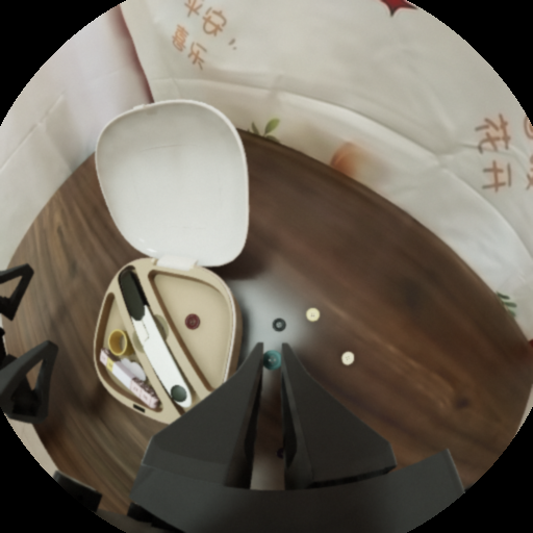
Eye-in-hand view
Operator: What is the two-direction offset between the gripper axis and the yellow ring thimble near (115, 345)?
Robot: To line the gripper up with the yellow ring thimble near (115, 345), it should move 0.121 metres to the left and 0.023 metres down.
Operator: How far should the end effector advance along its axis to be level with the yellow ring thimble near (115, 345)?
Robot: Along where the gripper points, the separation between its tips and the yellow ring thimble near (115, 345) is 0.008 metres.
